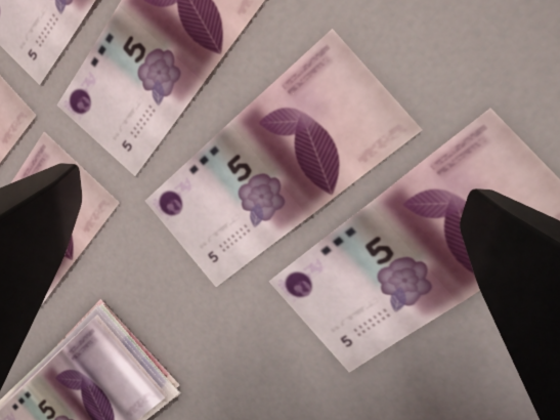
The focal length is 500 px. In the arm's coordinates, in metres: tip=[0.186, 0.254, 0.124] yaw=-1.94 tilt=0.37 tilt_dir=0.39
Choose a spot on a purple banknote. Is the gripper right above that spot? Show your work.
Purple banknote: at (354, 285)
Where the gripper would land: (328, 129)
Offset right in the image ≈ 0.020 m
Offset up in the image ≈ -0.078 m
Image right, in the arm's axes = (cos(yaw), sin(yaw)) = (cos(-1.94), sin(-1.94)) = (-0.361, -0.933)
Image up, in the arm's axes = (-sin(yaw), cos(yaw)) = (0.933, -0.361)
Move = offset right × image right + offset up × image up = 0.020 × (-0.361, -0.933) + (-0.078) × (0.933, -0.361) = (-0.080, 0.009) m
Target = tip + move = (0.186, 0.254) + (-0.080, 0.009) = (0.106, 0.263) m
Length of the move = √((-0.080)² + 0.009²) = 0.081 m
Lined up (within 0.02 m)? 0.081 ≥ 0.02, so no
